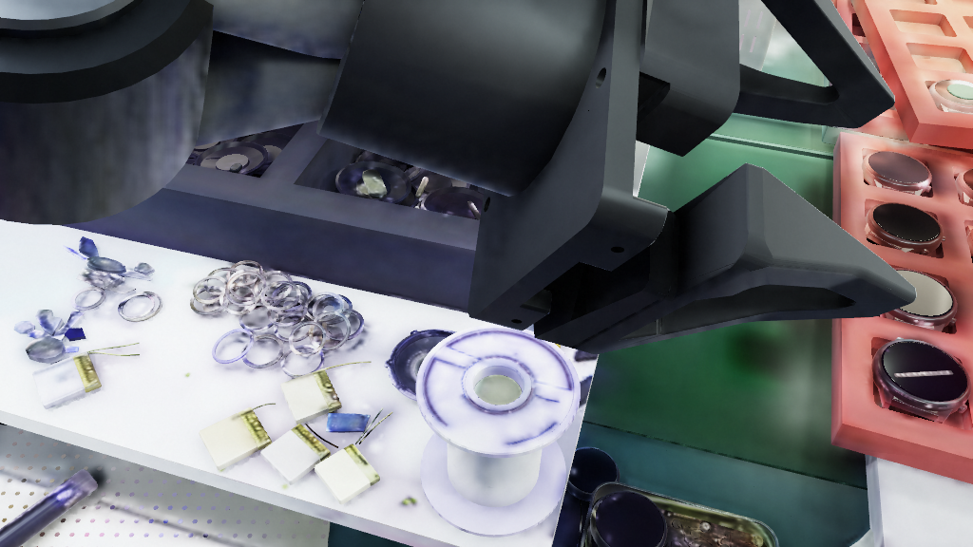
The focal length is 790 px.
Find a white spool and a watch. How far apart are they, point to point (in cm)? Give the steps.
White spool: at (477, 396), depth ≈ 29.8 cm
Watch: at (912, 374), depth ≈ 43.6 cm
Difference in the image plane ≈ 23.9 cm
Depth difference = 43.6 − 29.8 = 13.8 cm
Total distance = √(difference in the image plane² + depth difference²) = √(23.9² + 13.8²) = 27.6 cm
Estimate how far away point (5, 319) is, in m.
0.400
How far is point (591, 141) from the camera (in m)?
0.144
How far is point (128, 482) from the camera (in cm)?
41.6
